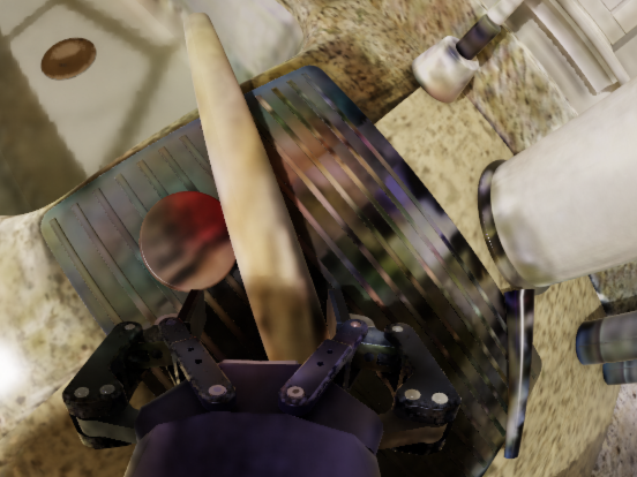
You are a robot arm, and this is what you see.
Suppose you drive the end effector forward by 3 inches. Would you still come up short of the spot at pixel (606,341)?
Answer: No.
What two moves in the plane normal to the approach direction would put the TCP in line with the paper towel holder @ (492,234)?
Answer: Right 9.2 inches, up 0.1 inches.
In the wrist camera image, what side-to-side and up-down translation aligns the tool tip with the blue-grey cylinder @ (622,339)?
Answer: Right 17.1 inches, down 4.4 inches.
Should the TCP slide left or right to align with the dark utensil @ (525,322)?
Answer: Right.
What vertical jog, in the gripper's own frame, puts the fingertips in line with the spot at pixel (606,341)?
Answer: Down 4.9 inches.
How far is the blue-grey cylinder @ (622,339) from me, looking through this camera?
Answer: About 10.1 inches.
